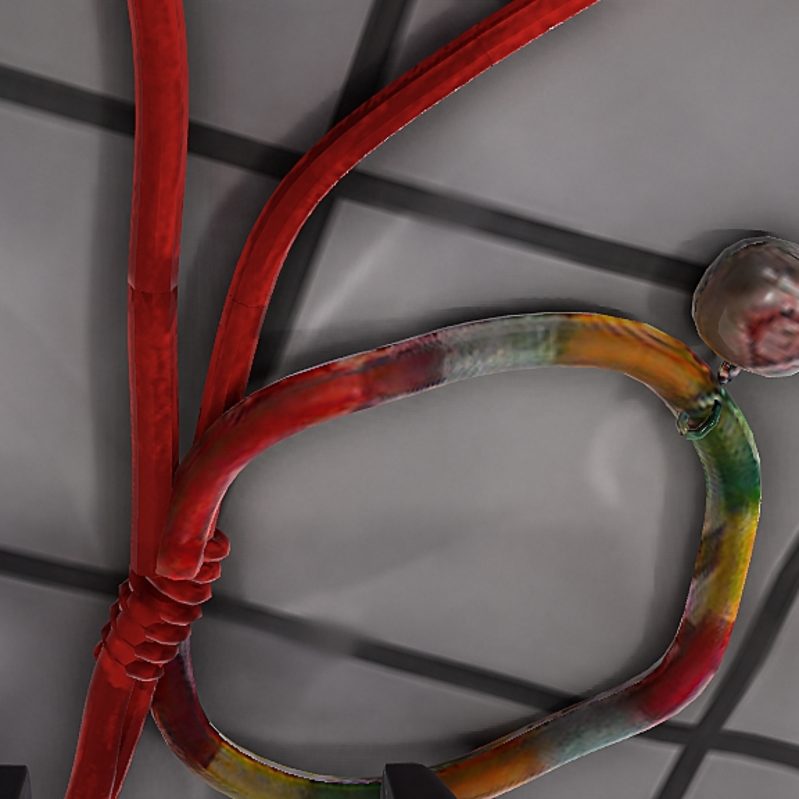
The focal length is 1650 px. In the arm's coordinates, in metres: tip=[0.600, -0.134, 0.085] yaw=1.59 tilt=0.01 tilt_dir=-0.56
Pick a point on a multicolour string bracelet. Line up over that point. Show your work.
Multicolour string bracelet: at (787, 305)
Where the gripper would land: (206, 634)
Gap right in the picture ≈ 0.041 m
Gap up in the picture ≈ 0.032 m
Picture right, in the arm's axes = (cos(yaw), sin(yaw)) = (cos(1.59), sin(1.59)) = (-0.019, 1.000)
Picture up, in the arm's axes = (-sin(yaw), cos(yaw)) = (-1.000, -0.019)
Move = gap right × picture right + gap up × picture up = 0.041 × (-0.019, 1.000) + 0.032 × (-1.000, -0.019) = (-0.033, 0.040) m
Goal = tip + move = (0.600, -0.134) + (-0.033, 0.040) = (0.567, -0.094) m
Distance to move = √((-0.033)² + 0.040²) = 0.052 m
Lined up before moving (within 0.02 m)? 0.052 ≥ 0.02, so no
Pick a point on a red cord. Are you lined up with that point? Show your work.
Red cord: at (161, 153)
Where the gripper would land: (206, 634)
Gap right in the picture ≈ -0.003 m
Gap up in the picture ≈ 0.043 m
Picture right, in the arm's axes = (cos(yaw), sin(yaw)) = (cos(1.59), sin(1.59)) = (-0.019, 1.000)
Picture up, in the arm's axes = (-sin(yaw), cos(yaw)) = (-1.000, -0.019)
Move = gap right × picture right + gap up × picture up = -0.003 × (-0.019, 1.000) + 0.043 × (-1.000, -0.019) = (-0.043, -0.004) m
Goal = tip + move = (0.600, -0.134) + (-0.043, -0.004) = (0.557, -0.138) m
Distance to move = √((-0.043)² + (-0.004)²) = 0.043 m
Lined up (within 0.02 m)? 0.043 ≥ 0.02, so no
